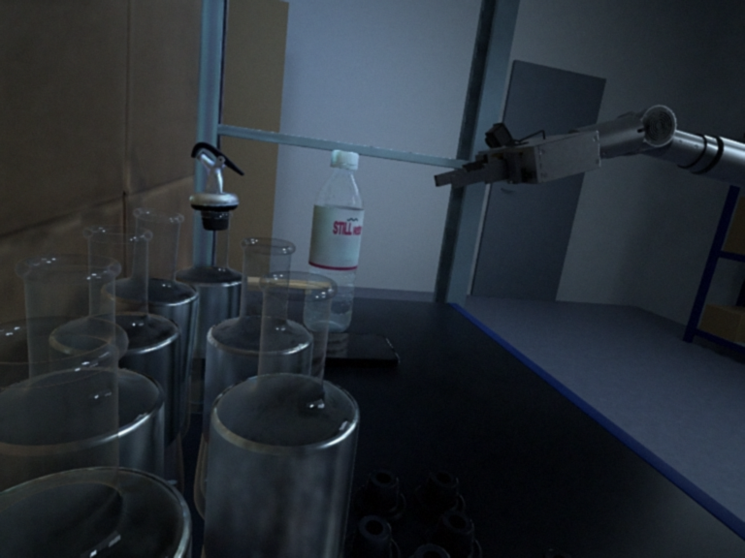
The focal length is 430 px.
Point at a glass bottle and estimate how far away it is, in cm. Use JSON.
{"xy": [299, 451], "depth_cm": 14.1}
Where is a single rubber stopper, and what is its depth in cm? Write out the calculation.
Position in the image: (447, 496)
Endpoints: (414, 504), (457, 489)
Apparent span = √((457 − 414)² + (504 − 489)²) = 46 px
True span ≈ 2.9 cm
Distance = focal length × true span ÷ apparent span = 430 × 2.9 ÷ 46 = 27.1 cm
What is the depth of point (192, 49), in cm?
53.9
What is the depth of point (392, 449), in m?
0.319
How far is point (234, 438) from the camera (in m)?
0.142
